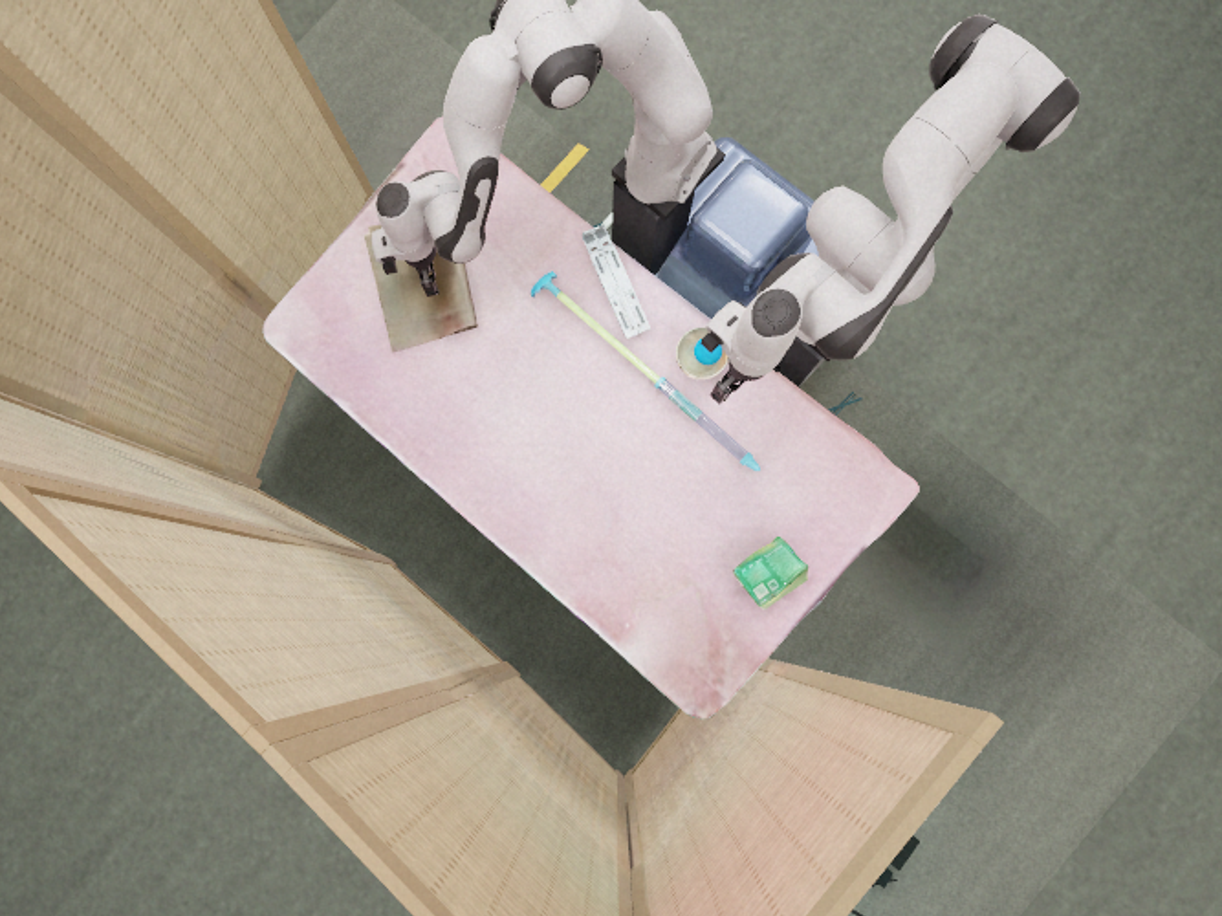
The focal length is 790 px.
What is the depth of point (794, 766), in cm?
113.8
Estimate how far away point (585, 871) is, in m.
1.283
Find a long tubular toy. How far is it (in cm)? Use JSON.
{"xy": [715, 429], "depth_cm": 174.3}
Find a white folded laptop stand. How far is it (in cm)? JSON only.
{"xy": [631, 306], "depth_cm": 180.4}
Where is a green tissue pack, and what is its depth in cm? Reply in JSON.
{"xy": [779, 576], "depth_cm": 166.3}
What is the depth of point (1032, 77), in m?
1.099
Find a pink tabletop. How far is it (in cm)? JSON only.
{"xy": [530, 449], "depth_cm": 179.5}
